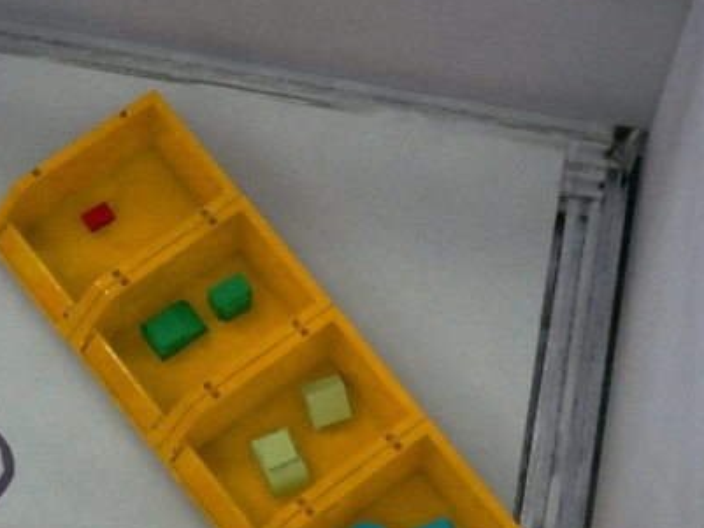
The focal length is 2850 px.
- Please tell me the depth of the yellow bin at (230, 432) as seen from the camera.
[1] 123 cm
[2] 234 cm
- [2] 234 cm
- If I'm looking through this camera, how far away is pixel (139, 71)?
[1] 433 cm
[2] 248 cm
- [2] 248 cm
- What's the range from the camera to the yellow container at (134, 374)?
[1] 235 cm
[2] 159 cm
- [1] 235 cm
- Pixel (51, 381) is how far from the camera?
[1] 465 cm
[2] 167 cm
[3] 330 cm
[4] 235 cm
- [4] 235 cm
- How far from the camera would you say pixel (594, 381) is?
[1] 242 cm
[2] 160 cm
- [1] 242 cm
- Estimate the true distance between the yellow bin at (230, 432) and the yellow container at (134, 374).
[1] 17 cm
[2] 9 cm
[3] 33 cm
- [2] 9 cm
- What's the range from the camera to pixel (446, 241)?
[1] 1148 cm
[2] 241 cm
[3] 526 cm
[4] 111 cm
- [2] 241 cm
